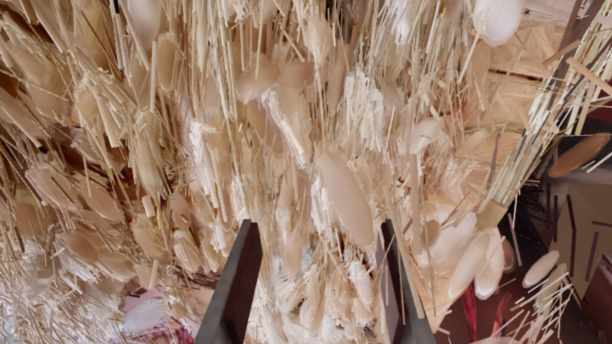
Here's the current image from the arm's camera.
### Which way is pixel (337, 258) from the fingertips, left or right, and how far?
right: 0.013 metres

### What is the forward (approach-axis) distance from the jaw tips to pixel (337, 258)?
0.060 metres

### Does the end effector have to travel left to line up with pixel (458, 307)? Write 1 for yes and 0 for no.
0

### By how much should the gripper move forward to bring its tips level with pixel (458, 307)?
0.134 metres

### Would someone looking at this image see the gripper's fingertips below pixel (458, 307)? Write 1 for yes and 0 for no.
0

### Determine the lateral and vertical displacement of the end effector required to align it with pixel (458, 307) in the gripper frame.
right: 0.194 metres; down: 0.303 metres

